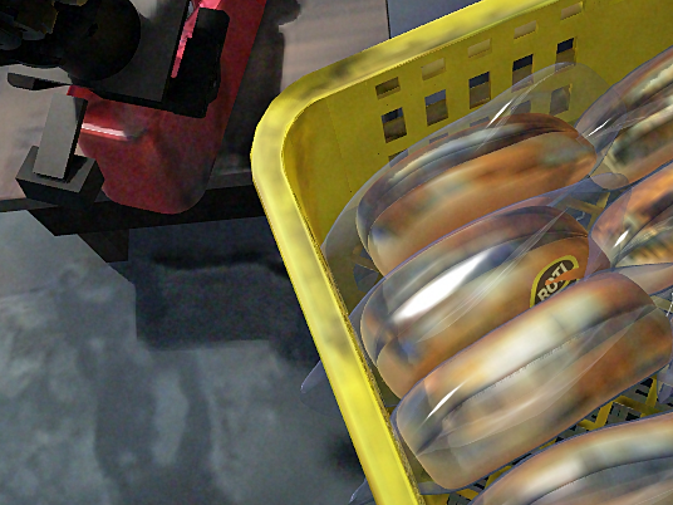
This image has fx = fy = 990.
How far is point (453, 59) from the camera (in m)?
0.510
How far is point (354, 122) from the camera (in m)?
0.533
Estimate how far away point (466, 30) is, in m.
0.496
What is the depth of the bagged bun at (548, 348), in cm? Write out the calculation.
Physical span: about 5.8 cm
Edge pixels: (525, 310), (588, 415)
Span in pixels = sqrt((588 - 525)^2 + (415 - 310)^2) = 122 px
Distance = focal length * physical span / span in pixels = 990 * 5.8 / 122 = 47.1 cm
